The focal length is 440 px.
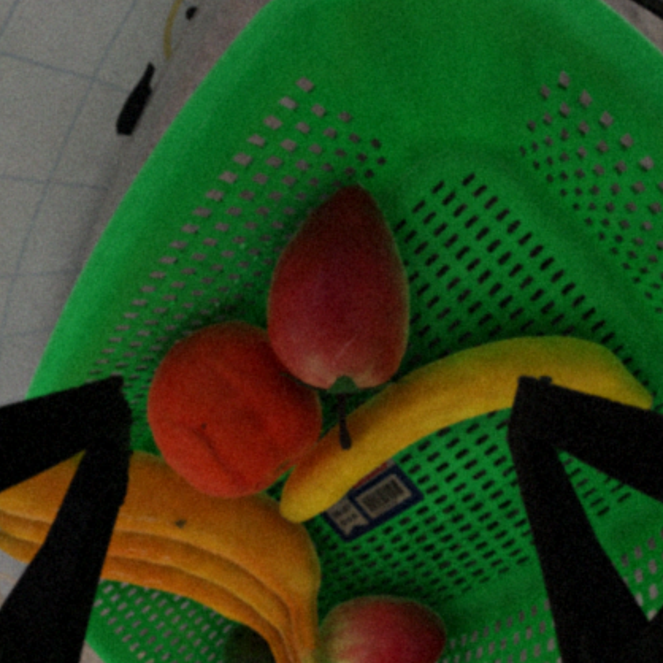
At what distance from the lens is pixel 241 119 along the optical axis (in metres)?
0.11

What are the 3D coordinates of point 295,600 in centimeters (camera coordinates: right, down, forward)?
(-1.7, 13.6, 19.5)

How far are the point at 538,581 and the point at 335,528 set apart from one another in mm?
113

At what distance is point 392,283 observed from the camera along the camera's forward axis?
15.3 cm

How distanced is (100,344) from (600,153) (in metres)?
0.18

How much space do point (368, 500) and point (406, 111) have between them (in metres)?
0.18

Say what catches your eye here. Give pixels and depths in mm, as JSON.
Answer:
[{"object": "green plastic basket", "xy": [459, 38], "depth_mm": 99}, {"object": "red tapered fruit", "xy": [324, 291], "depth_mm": 144}, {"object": "orange-red round fruit", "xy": [237, 389], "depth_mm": 159}]

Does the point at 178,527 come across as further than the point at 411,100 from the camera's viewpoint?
Yes

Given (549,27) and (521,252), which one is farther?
(521,252)

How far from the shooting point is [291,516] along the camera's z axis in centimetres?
20.3

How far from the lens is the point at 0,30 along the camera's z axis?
0.470ft

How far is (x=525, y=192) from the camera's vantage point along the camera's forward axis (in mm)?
163

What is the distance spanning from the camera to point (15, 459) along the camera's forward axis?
49mm

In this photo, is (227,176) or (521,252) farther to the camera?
(227,176)

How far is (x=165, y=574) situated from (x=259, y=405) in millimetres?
154

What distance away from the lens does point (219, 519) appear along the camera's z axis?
0.658 ft

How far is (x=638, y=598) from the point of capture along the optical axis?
169 millimetres

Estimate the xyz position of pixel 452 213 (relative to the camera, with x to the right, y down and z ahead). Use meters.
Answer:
(0.051, -0.049, 0.177)
